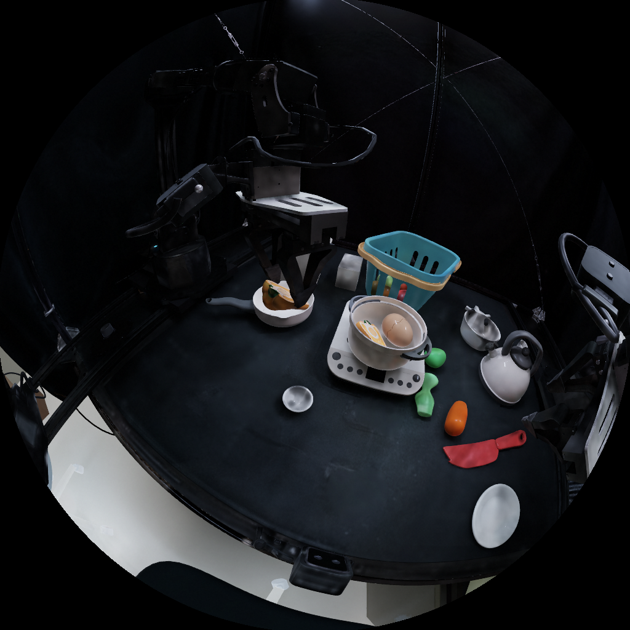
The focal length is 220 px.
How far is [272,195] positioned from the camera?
0.547 ft

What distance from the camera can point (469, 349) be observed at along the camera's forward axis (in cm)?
38.6

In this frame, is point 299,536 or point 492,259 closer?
point 299,536

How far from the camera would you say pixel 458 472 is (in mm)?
199

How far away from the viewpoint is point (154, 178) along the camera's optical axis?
406mm

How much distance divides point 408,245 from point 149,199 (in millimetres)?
723

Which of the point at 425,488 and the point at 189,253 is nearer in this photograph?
the point at 425,488

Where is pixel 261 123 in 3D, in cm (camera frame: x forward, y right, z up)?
(12.4, -4.3, 15.2)

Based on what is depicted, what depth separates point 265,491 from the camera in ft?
0.608

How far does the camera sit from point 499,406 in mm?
275

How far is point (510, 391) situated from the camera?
0.260 meters

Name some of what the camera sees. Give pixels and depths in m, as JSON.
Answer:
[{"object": "white round dish", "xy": [488, 490], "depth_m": 0.160}, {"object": "toy carrot", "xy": [458, 423], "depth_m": 0.227}, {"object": "teal basket", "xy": [419, 292], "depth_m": 0.371}, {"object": "white toy kettle", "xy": [497, 378], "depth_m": 0.282}]

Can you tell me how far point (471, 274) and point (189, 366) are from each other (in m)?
0.809

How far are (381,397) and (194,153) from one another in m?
0.751

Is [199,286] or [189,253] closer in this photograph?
[189,253]

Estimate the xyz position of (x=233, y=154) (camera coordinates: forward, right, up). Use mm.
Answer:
(567, -276, 543)

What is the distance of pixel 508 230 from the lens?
0.455 metres

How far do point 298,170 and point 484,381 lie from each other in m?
0.437
